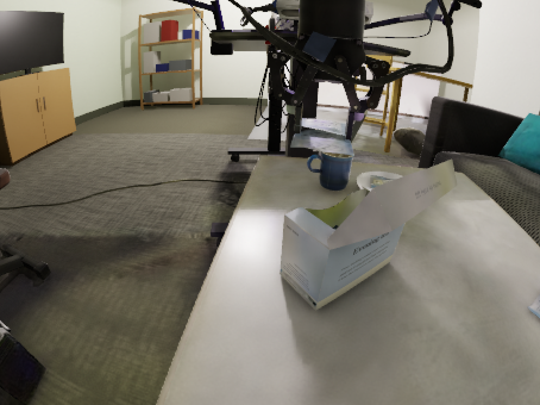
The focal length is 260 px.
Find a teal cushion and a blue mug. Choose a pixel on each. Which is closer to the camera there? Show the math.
Teal cushion: at (533, 154), depth ≈ 64.5 cm
Blue mug: at (332, 179), depth ≈ 46.9 cm
Compare the depths: 46.9 < 64.5
Answer: blue mug
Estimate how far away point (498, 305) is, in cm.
22.0
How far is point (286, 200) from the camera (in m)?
0.443
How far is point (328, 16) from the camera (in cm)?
22.6
